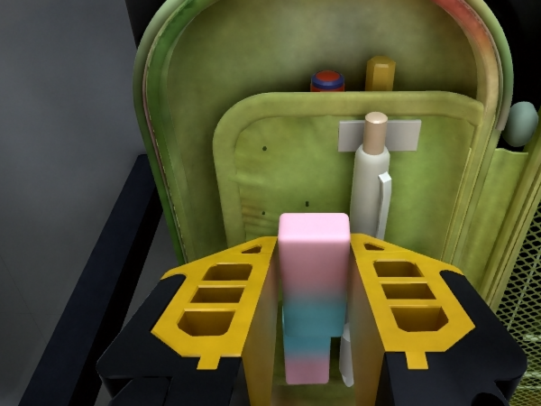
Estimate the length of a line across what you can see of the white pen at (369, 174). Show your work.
True size ≈ 1.1 cm
Opposite edges: (353, 173), (390, 177)
Size in the image = √((390 − 353)² + (177 − 173)²) = 37 px
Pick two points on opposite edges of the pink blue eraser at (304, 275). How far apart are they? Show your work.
True size ≈ 1.9 cm
Opposite edges: (280, 275), (348, 275)
Size in the image = 348 − 280 = 68 px
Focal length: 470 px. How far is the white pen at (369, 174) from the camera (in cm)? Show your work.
Depth = focal length × true size ÷ size in the image = 470 × 1.1 ÷ 37 = 14.0 cm
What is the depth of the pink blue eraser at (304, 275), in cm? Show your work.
Depth = focal length × true size ÷ size in the image = 470 × 1.9 ÷ 68 = 13.1 cm
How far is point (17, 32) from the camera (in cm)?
56.0
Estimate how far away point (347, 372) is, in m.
0.211
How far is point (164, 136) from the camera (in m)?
0.133
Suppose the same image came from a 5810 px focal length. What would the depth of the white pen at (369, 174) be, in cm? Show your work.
Depth = focal length × true size ÷ size in the image = 5810 × 1.1 ÷ 37 = 172.7 cm
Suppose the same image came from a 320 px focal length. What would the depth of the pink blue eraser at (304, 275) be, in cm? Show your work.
Depth = focal length × true size ÷ size in the image = 320 × 1.9 ÷ 68 = 8.9 cm
